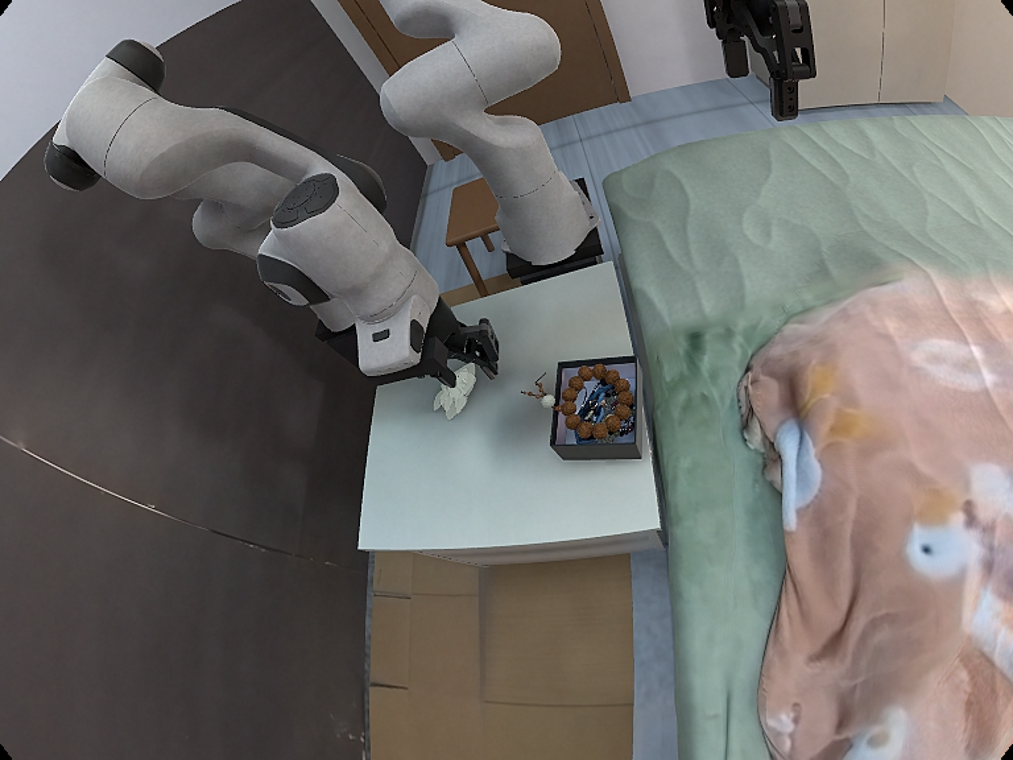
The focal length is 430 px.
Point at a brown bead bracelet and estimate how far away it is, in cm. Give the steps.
Position in the image: (599, 368)
Opposite edges: (564, 421), (606, 370)
Span in the image = sqrt((606 - 564)**2 + (421 - 370)**2) = 66 px
True span ~ 8.4 cm
Distance from the camera = focal length * true span / span in the image = 430 * 8.4 / 66 = 54.7 cm
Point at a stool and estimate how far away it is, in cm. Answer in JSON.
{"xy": [468, 219], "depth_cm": 113.1}
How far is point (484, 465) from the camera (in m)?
0.600
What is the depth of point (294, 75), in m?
1.107
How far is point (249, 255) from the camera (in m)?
0.670
